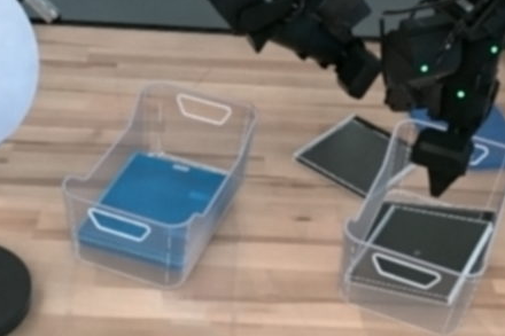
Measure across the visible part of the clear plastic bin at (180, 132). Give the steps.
Real size ≈ 16.4 cm
Edge pixels: (109, 149), (222, 217)
Size in pixels = √((222 - 109)² + (217 - 149)²) = 132 px
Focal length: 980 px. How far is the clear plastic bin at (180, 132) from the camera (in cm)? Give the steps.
Depth = focal length × real size / size in pixels = 980 × 16.4 / 132 = 121.8 cm
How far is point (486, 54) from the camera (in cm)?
102.9
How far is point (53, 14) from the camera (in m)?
1.57
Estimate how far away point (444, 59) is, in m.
1.01
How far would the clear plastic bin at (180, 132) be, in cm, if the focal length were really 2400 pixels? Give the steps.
Depth = focal length × real size / size in pixels = 2400 × 16.4 / 132 = 298.2 cm
